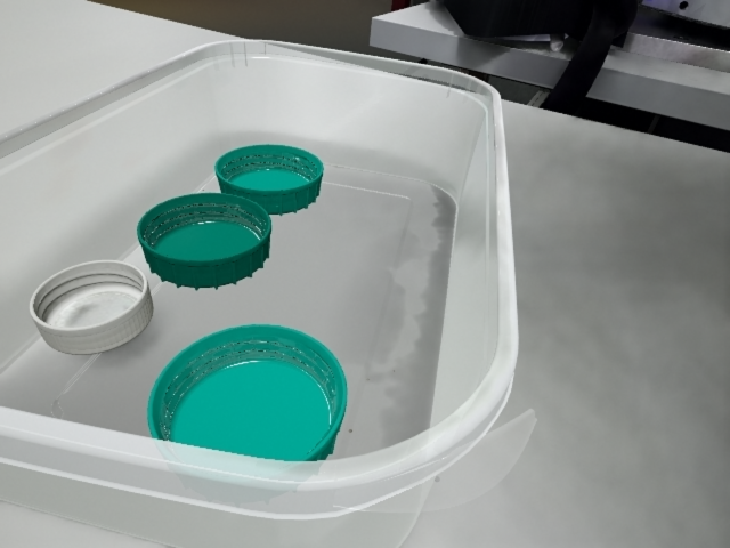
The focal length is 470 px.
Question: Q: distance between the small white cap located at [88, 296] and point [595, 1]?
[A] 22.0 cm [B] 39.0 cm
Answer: B

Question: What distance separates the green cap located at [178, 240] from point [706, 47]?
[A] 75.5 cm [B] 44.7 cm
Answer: B

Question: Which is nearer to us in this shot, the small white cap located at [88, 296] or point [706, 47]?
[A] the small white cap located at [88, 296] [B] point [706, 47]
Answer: A

